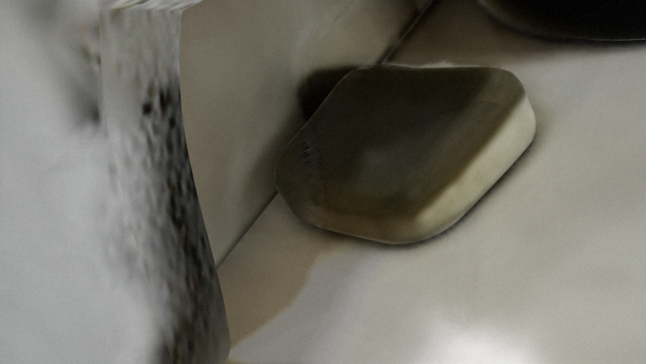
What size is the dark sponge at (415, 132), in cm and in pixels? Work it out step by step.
True span ≈ 6.3 cm
Opposite edges: (326, 229), (477, 66)
Span in pixels = √((477 - 326)² + (229 - 66)²) = 222 px
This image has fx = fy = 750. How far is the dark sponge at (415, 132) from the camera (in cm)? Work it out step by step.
Depth = focal length · true span / span in pixels = 750 · 6.3 / 222 = 21.3 cm
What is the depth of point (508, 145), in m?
0.200
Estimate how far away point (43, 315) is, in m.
0.060
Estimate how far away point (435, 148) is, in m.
0.196
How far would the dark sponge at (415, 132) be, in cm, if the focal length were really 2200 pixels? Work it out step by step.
Depth = focal length · true span / span in pixels = 2200 · 6.3 / 222 = 62.4 cm
